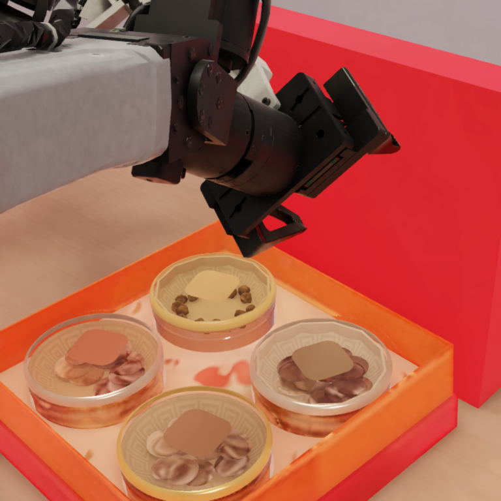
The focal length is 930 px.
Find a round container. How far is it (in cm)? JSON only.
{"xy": [106, 351], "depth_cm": 76.0}
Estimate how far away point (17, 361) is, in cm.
79.8
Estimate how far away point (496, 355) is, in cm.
78.8
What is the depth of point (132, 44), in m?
0.42
